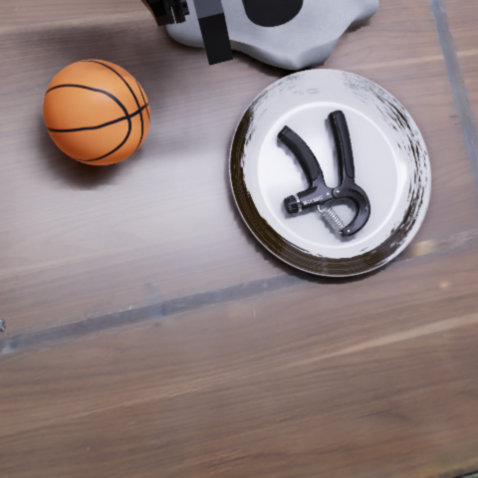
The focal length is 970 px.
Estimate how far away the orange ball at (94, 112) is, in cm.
103.3
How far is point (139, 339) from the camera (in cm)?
110.1
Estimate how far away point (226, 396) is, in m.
1.115
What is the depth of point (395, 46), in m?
1.257
